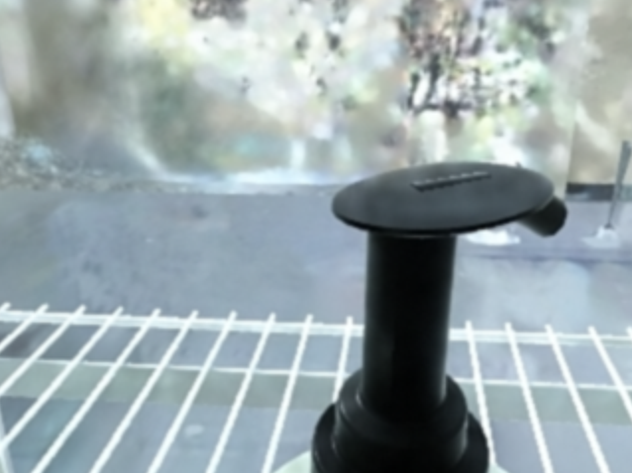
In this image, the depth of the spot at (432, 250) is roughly 7.0 cm.
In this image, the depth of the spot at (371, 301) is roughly 7.7 cm.
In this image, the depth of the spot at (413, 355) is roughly 7.6 cm.
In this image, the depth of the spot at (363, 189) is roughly 7.5 cm.
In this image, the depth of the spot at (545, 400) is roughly 32.8 cm.
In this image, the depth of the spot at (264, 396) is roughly 35.5 cm.
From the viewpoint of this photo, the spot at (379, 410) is 8.1 cm away.
